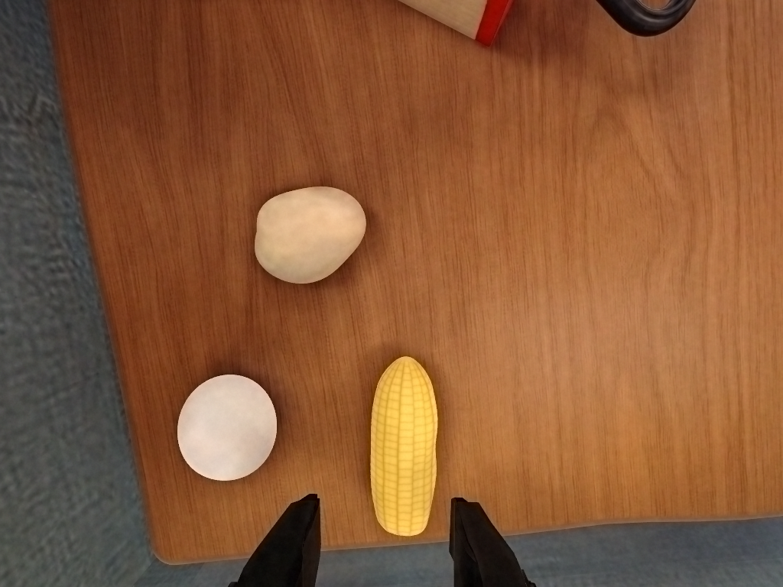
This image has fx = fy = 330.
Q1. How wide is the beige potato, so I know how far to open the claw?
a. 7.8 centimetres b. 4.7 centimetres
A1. b. 4.7 centimetres

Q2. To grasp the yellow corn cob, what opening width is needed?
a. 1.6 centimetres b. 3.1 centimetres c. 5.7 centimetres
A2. b. 3.1 centimetres

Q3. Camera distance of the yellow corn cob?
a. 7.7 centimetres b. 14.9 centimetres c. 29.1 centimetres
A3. b. 14.9 centimetres

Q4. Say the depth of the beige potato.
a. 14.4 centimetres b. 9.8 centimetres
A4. a. 14.4 centimetres

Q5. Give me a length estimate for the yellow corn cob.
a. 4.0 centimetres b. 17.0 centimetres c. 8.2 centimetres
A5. c. 8.2 centimetres

